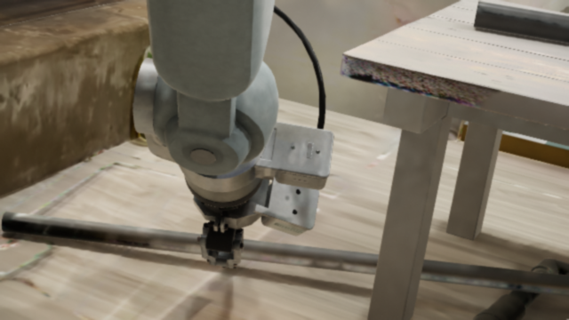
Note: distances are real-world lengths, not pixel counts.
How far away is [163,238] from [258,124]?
355 mm

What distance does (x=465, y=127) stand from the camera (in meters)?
1.588

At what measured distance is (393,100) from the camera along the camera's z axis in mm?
832

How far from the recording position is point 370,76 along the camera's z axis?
79.6cm

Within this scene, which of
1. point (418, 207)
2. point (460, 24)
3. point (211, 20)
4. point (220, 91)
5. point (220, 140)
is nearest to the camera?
point (211, 20)

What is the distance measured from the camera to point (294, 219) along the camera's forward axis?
0.873 m

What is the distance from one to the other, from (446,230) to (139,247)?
396 mm

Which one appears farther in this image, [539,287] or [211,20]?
[539,287]

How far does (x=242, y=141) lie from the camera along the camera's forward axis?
709mm

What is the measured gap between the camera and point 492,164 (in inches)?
46.75

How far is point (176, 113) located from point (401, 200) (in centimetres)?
29.5

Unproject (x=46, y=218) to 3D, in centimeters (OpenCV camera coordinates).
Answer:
(-25.2, 6.2, 104.0)

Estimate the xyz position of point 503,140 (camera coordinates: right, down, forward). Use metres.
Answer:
(0.351, -0.031, 1.567)

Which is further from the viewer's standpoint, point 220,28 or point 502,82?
point 502,82

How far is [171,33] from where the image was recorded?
0.607 metres

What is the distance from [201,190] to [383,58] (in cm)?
18.6

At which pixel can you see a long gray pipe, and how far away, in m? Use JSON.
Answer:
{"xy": [37, 228], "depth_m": 1.035}

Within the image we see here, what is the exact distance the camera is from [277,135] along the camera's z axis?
789 millimetres
